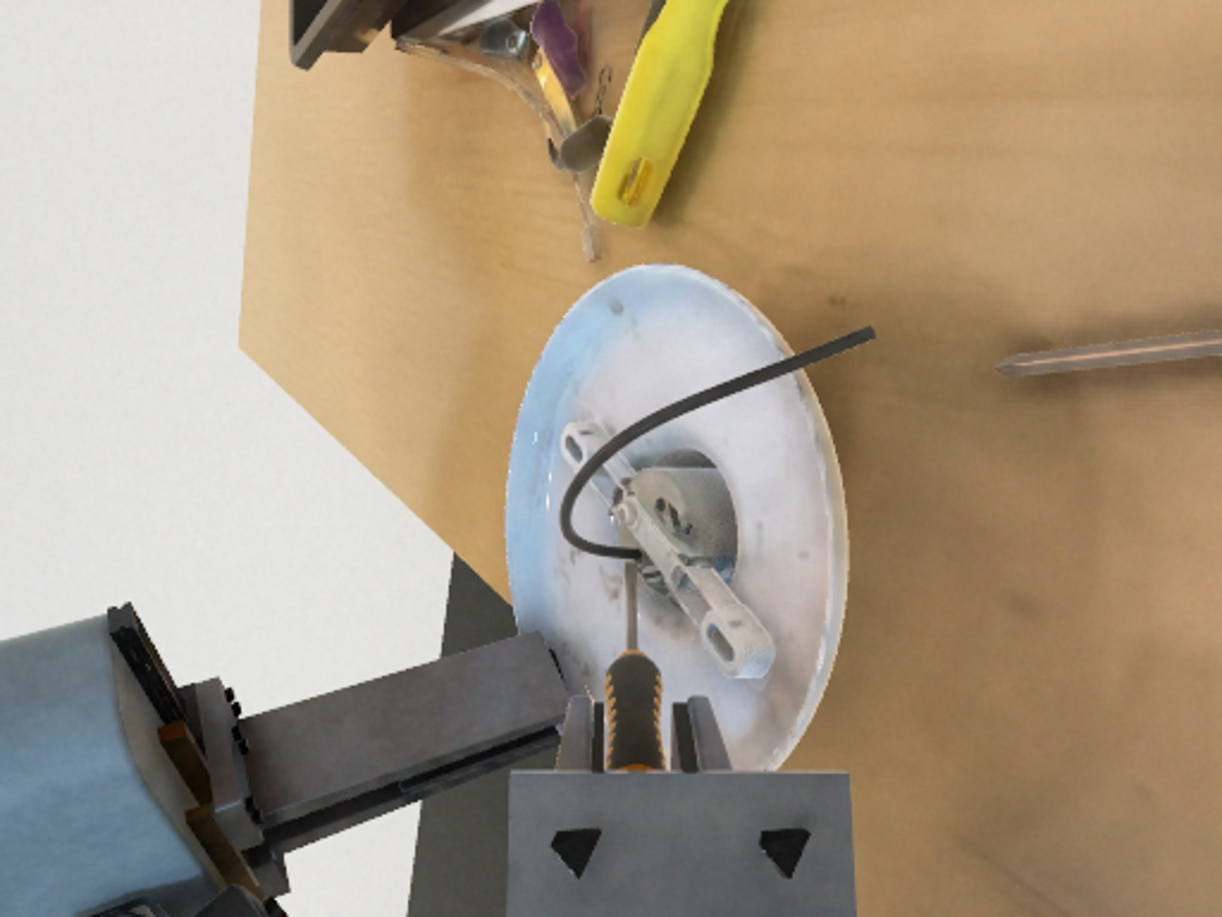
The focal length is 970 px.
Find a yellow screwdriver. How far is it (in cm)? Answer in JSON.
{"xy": [667, 96], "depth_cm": 30.4}
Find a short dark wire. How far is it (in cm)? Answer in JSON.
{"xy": [841, 345], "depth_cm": 20.0}
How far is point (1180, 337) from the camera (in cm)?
17.9
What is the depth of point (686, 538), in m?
0.25
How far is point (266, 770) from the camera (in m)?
0.26
